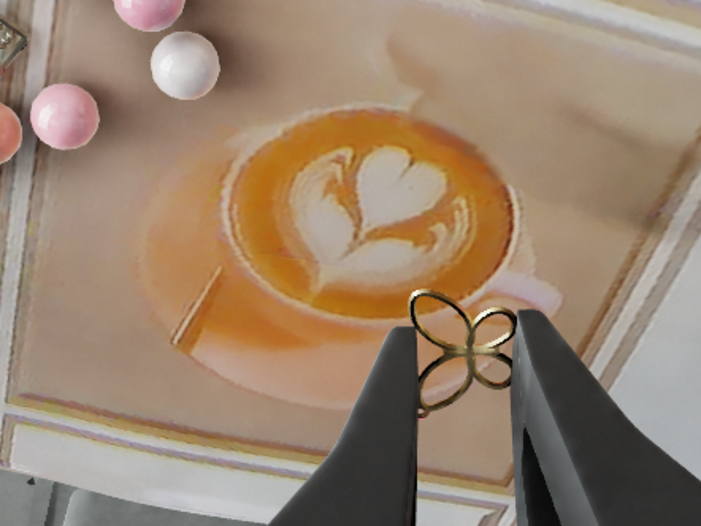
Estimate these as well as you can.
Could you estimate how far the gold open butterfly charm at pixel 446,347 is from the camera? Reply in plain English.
Close to 147 mm.
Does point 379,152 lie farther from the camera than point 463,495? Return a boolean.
false
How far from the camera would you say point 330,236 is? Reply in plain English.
188 mm or so.
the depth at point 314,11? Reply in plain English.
163 mm.
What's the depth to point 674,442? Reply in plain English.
Point 674,442 sits about 219 mm away.
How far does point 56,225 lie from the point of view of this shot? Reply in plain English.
186 mm, roughly.
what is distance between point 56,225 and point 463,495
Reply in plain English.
Straight line: 95 mm.
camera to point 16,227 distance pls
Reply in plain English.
Depth: 186 mm.
